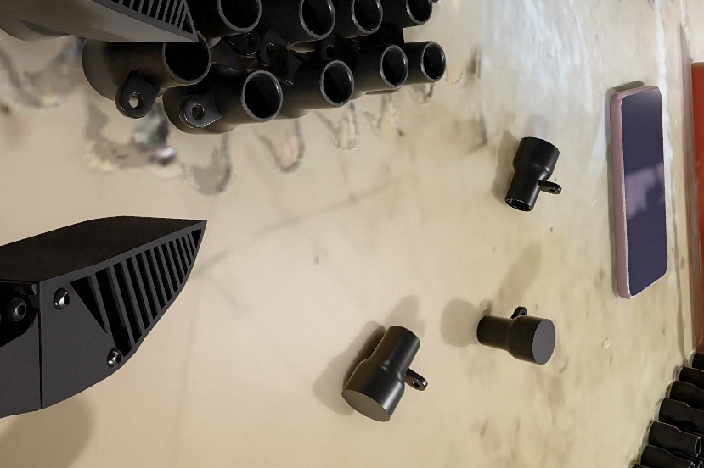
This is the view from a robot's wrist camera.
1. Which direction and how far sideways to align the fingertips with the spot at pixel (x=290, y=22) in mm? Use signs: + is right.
5
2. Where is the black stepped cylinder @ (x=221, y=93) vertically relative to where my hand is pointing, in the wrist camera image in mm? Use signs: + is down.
-13
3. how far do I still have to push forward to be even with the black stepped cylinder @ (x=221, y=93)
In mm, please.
65
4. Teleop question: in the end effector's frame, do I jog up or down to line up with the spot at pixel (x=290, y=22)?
up
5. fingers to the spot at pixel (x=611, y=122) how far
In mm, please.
428
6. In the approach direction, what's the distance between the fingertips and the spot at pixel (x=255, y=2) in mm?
67
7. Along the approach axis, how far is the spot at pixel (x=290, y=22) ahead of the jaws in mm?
85
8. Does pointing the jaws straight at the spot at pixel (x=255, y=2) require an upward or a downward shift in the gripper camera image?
up
